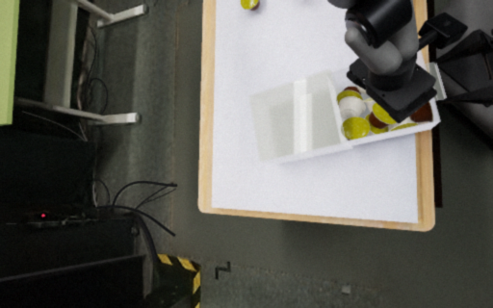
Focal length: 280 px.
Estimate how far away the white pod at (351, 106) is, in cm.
60.0
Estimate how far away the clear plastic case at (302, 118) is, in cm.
59.2
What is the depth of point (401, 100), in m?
0.390
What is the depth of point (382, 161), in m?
0.606
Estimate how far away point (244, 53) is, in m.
0.783
